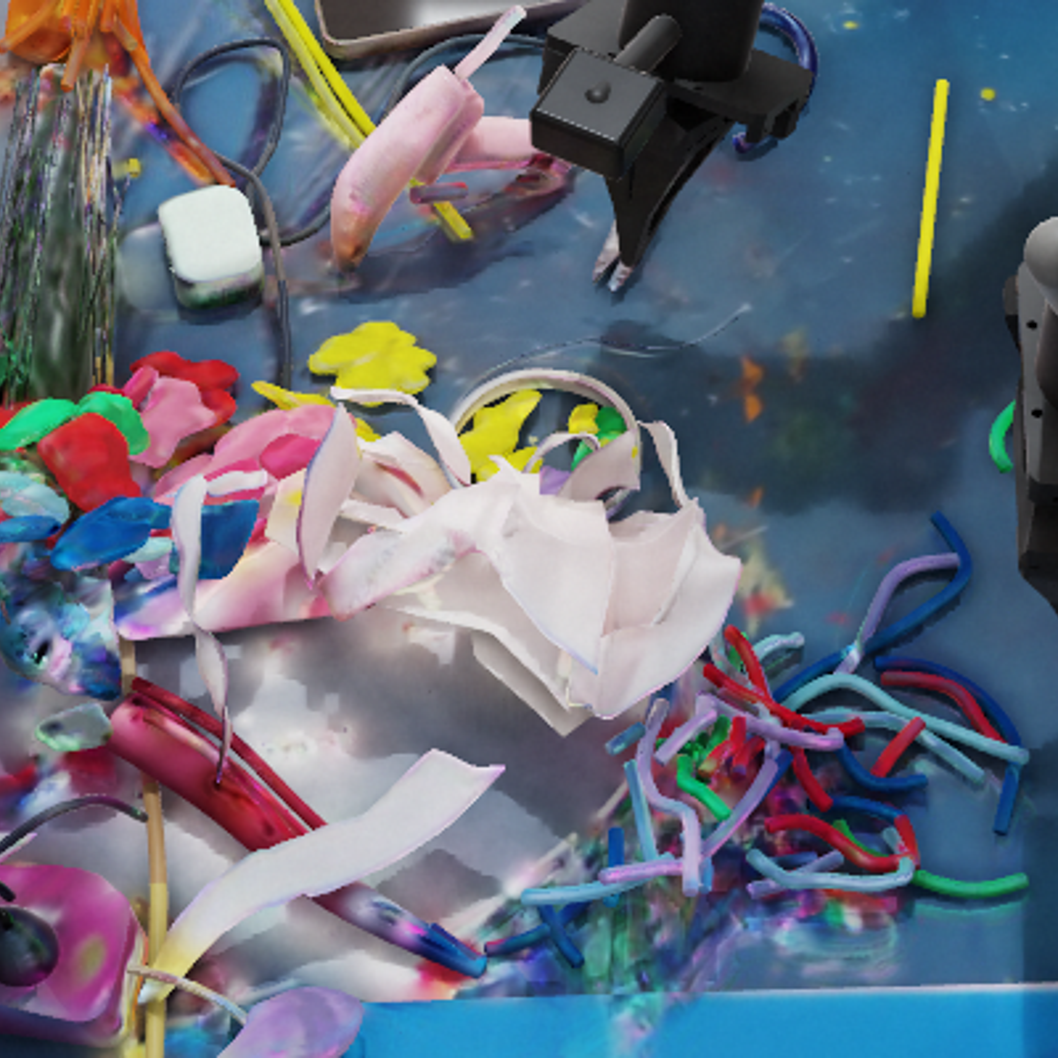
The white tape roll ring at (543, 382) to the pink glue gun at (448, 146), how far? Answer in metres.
Measured in 3D, the distance from the white tape roll ring at (543, 382) to the pink glue gun at (448, 146) is 0.12 m.

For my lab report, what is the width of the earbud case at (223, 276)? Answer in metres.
The real width of the earbud case at (223, 276) is roughly 0.04 m.

